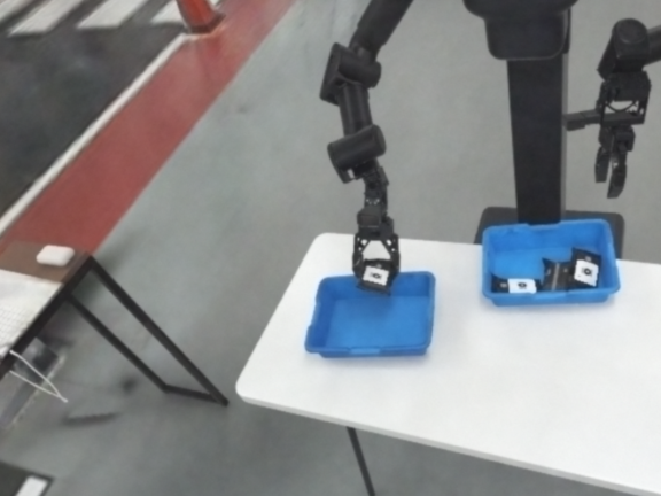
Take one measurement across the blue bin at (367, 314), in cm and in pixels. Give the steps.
True span ≈ 31.7 cm
Edges: (312, 316), (433, 313)
Span in the image = √((433 − 312)² + (316 − 313)²) = 121 px
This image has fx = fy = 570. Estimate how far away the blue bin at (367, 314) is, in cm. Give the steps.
Distance from the camera = focal length × true span / span in the image = 570 × 31.7 / 121 = 149.3 cm
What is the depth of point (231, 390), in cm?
240.0
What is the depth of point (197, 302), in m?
2.781
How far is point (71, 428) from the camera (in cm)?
245.4
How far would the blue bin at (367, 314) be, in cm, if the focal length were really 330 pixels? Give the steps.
Distance from the camera = focal length × true span / span in the image = 330 × 31.7 / 121 = 86.5 cm
